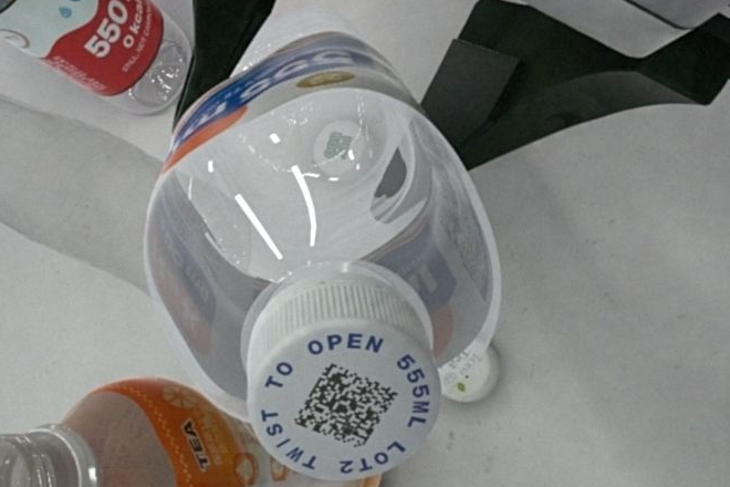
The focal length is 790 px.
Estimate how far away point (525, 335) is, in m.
0.362
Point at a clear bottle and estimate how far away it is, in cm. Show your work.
Location: (240, 223)
Edge pixels: (155, 308), (457, 156)
Apparent size = sqrt((457 - 155)^2 + (308 - 156)^2) = 338 px
True size ≈ 6.3 cm
Distance from the camera = focal length * true size / apparent size = 790 * 6.3 / 338 = 14.7 cm
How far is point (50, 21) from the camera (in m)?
0.389
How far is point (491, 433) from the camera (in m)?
0.362
